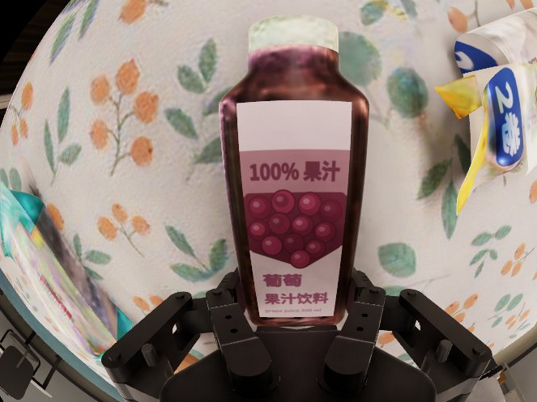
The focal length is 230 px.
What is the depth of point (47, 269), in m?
0.13
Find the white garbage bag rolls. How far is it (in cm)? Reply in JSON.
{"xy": [509, 108], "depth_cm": 7.2}
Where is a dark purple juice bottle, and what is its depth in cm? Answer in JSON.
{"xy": [289, 105], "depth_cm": 7.8}
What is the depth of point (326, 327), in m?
0.08
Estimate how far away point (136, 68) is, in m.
0.10
